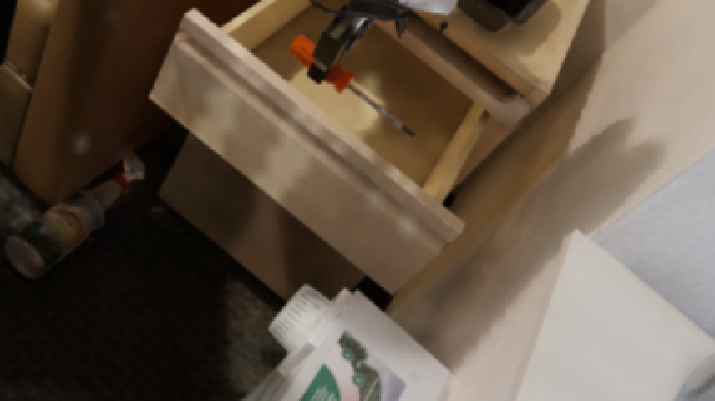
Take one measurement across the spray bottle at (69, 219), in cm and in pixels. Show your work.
Real size ~ 30.7 cm
Endpoints: (13, 266), (140, 161)
Size in the image = sqrt((140 - 13)**2 + (266 - 161)**2) = 165 px
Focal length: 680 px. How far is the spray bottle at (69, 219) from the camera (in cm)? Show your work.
Depth = focal length * real size / size in the image = 680 * 30.7 / 165 = 126.5 cm
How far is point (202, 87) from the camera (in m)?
0.801
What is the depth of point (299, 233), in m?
1.174
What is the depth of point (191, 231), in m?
1.388
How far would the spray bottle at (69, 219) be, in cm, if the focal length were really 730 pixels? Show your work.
Depth = focal length * real size / size in the image = 730 * 30.7 / 165 = 135.8 cm
